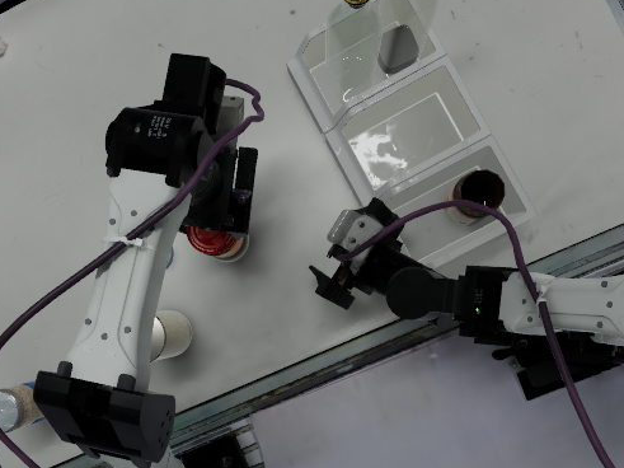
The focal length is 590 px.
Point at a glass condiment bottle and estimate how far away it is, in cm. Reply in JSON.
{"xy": [361, 23], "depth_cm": 66.3}
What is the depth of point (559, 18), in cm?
83.4
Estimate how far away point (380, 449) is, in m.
0.862
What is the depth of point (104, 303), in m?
0.479
